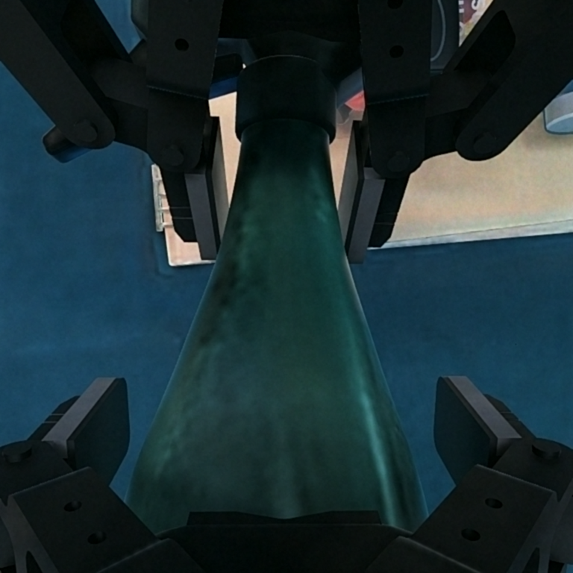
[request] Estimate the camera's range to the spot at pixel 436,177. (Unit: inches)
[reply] About 13.4 in
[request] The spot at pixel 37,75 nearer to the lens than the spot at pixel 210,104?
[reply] Yes
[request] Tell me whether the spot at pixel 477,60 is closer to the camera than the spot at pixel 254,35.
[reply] No
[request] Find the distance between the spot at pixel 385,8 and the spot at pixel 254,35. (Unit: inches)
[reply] About 1.0 in
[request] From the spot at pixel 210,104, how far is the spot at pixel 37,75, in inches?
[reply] About 9.8 in
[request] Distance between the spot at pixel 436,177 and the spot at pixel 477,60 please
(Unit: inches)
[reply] About 8.9 in
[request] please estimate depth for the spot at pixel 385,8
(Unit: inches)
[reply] About 3.5 in
